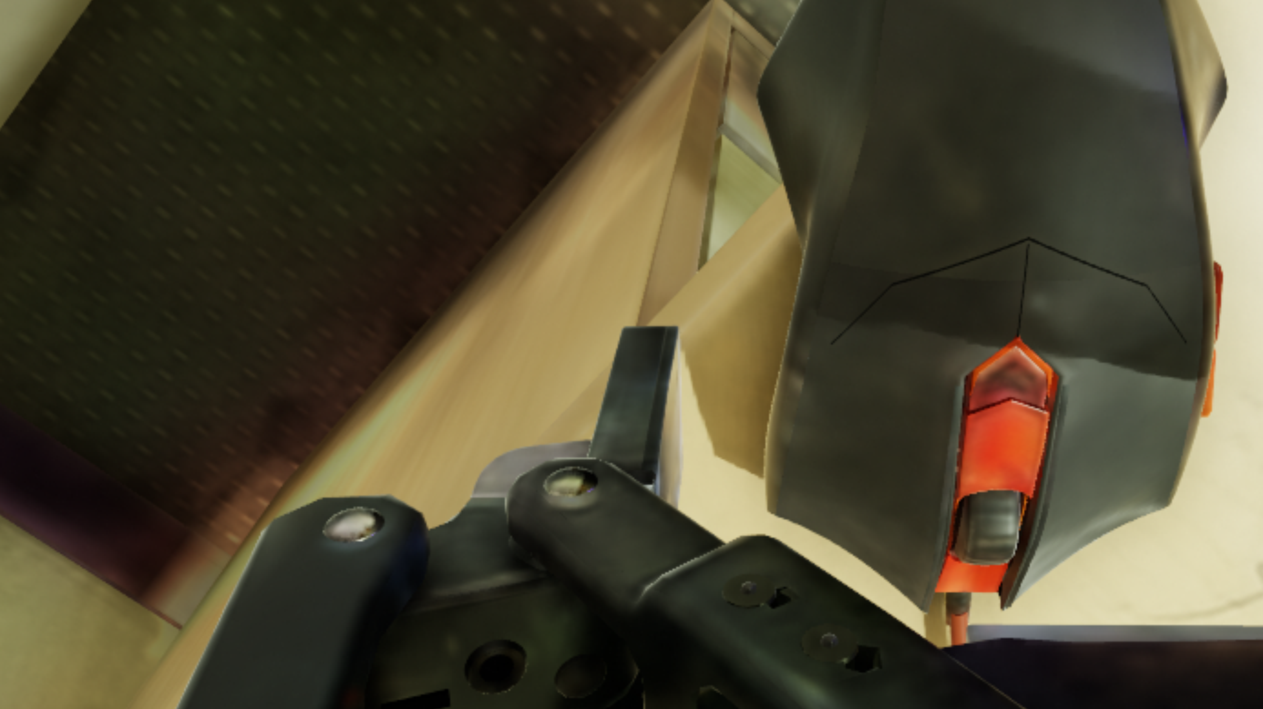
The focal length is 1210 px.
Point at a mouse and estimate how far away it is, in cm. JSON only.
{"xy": [943, 352], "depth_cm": 16.5}
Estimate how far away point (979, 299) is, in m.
0.16
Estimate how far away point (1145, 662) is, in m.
0.09
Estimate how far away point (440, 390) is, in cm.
61.6
